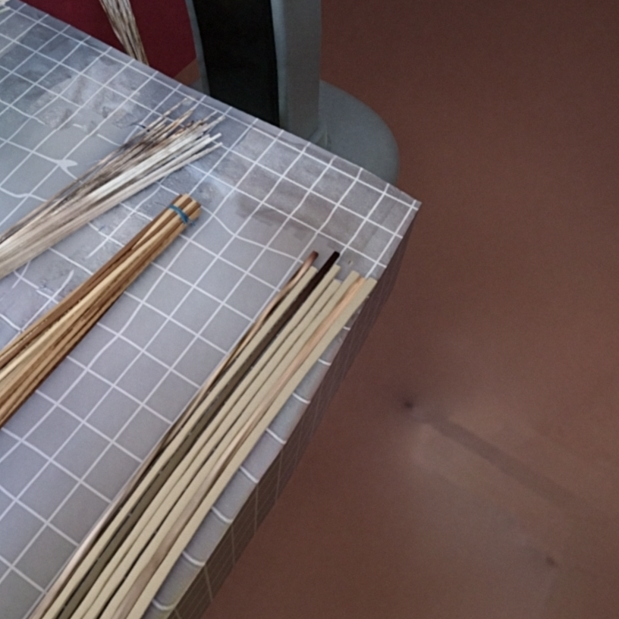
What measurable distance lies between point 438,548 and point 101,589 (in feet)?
3.06

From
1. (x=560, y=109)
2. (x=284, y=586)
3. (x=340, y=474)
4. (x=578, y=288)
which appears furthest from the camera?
(x=560, y=109)

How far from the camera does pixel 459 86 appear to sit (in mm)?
2153

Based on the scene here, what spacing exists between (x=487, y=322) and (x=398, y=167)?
0.41 m

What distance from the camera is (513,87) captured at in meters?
2.17

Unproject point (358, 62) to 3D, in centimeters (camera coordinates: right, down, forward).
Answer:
(14.3, -72.0, 217.5)

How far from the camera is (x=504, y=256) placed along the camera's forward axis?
6.092ft

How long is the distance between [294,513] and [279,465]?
0.71m

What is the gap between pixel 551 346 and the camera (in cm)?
173.7

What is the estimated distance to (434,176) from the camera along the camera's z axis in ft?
6.47

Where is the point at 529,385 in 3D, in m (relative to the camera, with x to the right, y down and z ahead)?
(0.486, 0.168, 1.682)

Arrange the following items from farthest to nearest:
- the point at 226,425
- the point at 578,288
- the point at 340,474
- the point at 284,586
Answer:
the point at 578,288
the point at 340,474
the point at 284,586
the point at 226,425

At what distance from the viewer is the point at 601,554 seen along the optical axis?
150.5 cm

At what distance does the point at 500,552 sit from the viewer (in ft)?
4.89

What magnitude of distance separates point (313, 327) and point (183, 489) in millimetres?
227

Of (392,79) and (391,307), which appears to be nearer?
(391,307)

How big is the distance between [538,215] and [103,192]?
4.352 ft

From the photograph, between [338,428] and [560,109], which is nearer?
[338,428]

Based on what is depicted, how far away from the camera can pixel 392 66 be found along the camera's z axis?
217.8 cm

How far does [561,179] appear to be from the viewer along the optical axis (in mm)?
2000

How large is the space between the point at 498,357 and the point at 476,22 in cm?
116.2

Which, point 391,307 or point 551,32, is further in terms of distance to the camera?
point 551,32

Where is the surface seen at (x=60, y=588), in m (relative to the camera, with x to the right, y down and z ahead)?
(-0.227, 0.253, 0.690)
